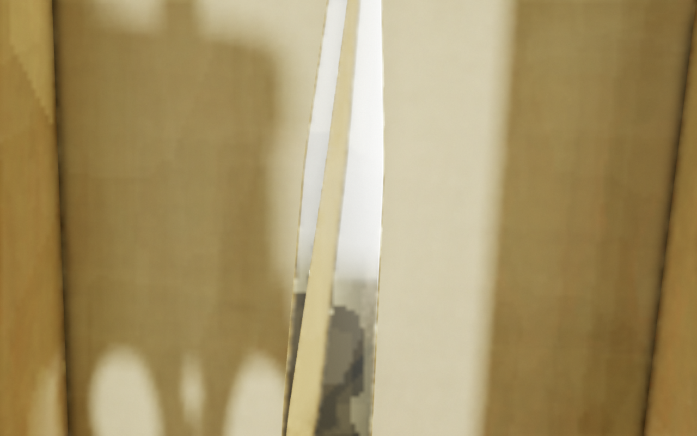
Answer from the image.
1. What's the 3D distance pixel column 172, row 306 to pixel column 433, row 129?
7.5cm
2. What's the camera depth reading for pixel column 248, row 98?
17.8cm
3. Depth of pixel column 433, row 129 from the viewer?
17.7cm
